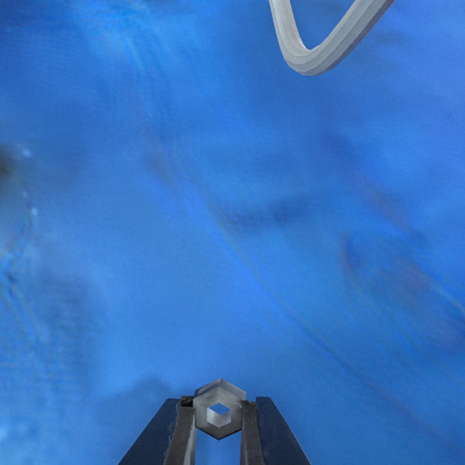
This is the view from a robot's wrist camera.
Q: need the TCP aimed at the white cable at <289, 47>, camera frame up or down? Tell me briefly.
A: Head up to aim at the white cable at <289, 47>.
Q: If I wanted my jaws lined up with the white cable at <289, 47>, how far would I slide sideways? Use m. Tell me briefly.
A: Roughly 0.013 meters right for the white cable at <289, 47>.
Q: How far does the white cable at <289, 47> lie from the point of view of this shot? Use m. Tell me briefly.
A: Estimated at 0.107 meters.
